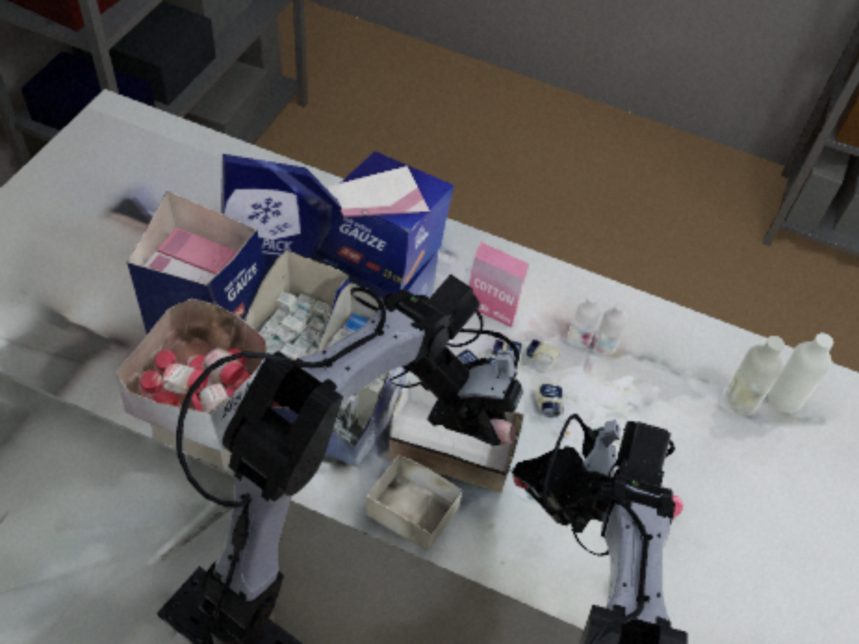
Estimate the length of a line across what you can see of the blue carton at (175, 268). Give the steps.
Physical size ≈ 18.2 cm
Edge pixels: (133, 248), (250, 304)
Apparent size = √((250 - 133)² + (304 - 248)²) = 130 px
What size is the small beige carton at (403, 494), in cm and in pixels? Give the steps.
Physical size ≈ 11.8 cm
Edge pixels: (378, 479), (448, 522)
Apparent size = √((448 - 378)² + (522 - 479)²) = 82 px
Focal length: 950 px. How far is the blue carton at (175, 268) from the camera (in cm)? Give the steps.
Depth = focal length · physical size / apparent size = 950 · 18.2 / 130 = 133.0 cm
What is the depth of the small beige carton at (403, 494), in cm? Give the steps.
Depth = focal length · physical size / apparent size = 950 · 11.8 / 82 = 136.7 cm
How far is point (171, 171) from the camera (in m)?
1.765
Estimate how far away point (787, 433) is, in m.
1.559
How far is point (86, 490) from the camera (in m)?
1.442
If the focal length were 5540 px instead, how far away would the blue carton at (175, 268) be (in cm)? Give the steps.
Depth = focal length · physical size / apparent size = 5540 · 18.2 / 130 = 775.6 cm
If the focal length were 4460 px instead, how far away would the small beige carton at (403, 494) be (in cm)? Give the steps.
Depth = focal length · physical size / apparent size = 4460 · 11.8 / 82 = 641.8 cm
